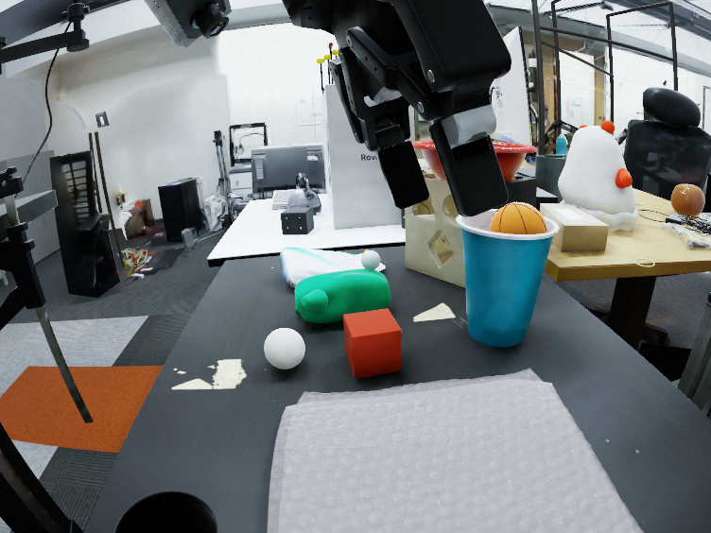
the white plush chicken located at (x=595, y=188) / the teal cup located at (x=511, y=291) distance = 459 millimeters
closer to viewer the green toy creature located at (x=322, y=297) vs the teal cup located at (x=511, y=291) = The teal cup
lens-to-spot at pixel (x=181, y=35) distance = 186 millimeters
